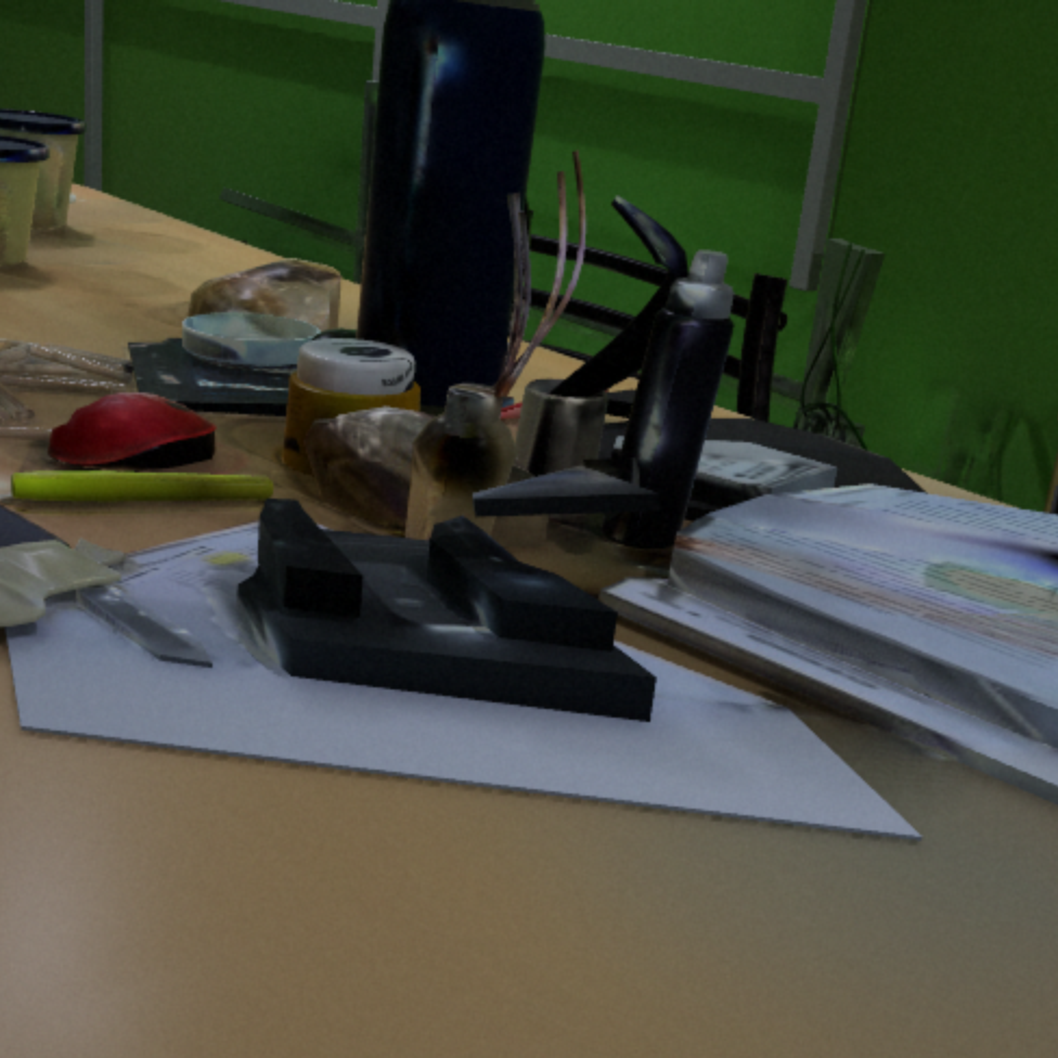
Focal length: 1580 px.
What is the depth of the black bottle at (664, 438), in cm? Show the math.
Actual size ≈ 13.1 cm
Opposite edges: (636, 548), (695, 317)
Size in the image = √((695 − 636)² + (548 − 317)²) = 238 px
Distance from the camera = focal length × actual size ÷ size in the image = 1580 × 13.1 ÷ 238 = 87.0 cm
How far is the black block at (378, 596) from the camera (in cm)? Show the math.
Actual size ≈ 16.7 cm
Opposite edges: (245, 580), (615, 627)
Size in the image = √((615 − 245)² + (627 − 580)²) = 373 px
Distance from the camera = focal length × actual size ÷ size in the image = 1580 × 16.7 ÷ 373 = 70.7 cm
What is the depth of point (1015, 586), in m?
0.817
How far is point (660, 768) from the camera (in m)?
0.622
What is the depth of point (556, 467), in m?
0.900
